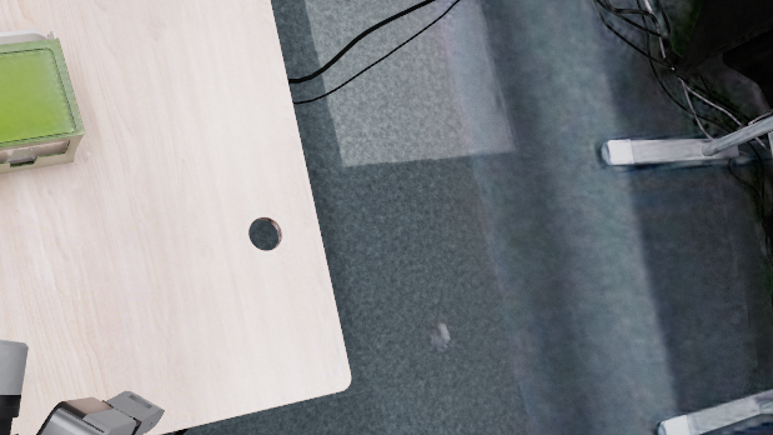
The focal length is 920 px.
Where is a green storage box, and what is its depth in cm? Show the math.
Pixel: (4, 89)
Opposite edges: (2, 44), (23, 171)
Span in pixels = sqrt((23 - 2)^2 + (171 - 44)^2) = 129 px
Real span ≈ 16.5 cm
Distance from the camera = focal length * real span / span in pixels = 920 * 16.5 / 129 = 117.7 cm
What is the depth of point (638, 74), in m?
2.532
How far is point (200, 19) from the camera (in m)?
1.348
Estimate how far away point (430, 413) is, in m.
2.133
